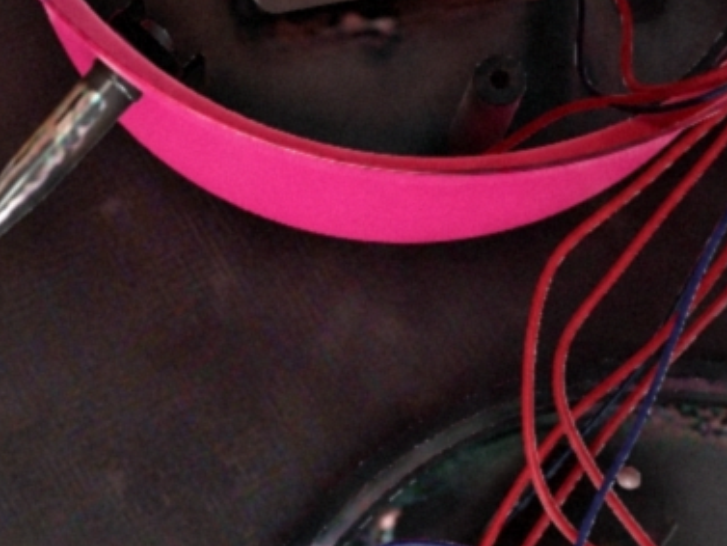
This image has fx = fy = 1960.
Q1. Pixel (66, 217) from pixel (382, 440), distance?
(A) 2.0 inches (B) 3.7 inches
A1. A

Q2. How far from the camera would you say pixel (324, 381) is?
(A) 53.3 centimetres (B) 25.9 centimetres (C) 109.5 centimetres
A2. B

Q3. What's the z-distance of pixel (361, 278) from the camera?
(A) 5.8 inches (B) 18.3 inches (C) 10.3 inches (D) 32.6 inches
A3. C

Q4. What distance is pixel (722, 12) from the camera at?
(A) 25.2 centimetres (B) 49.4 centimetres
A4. A

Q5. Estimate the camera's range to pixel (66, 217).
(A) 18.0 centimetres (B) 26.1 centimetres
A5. B

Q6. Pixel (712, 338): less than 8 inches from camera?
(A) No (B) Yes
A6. A

